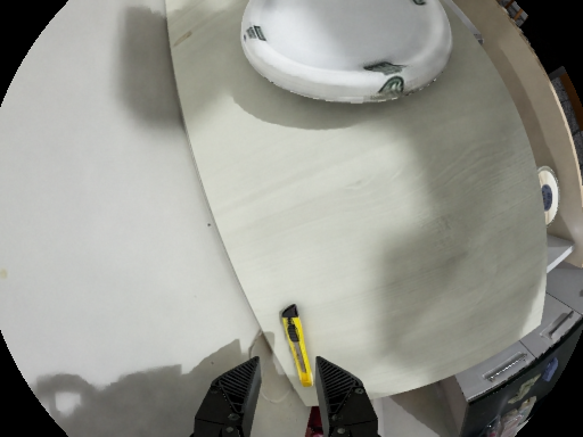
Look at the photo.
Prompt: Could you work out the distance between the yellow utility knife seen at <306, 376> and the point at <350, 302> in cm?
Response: 11.9 centimetres

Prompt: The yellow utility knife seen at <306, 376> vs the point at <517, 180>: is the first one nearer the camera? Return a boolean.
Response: false

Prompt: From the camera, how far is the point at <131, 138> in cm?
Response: 16.7 centimetres

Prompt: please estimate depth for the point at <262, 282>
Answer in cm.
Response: 21.8 centimetres

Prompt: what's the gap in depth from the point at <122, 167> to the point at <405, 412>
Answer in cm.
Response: 71.4 centimetres

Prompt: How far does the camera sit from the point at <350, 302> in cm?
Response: 19.5 centimetres

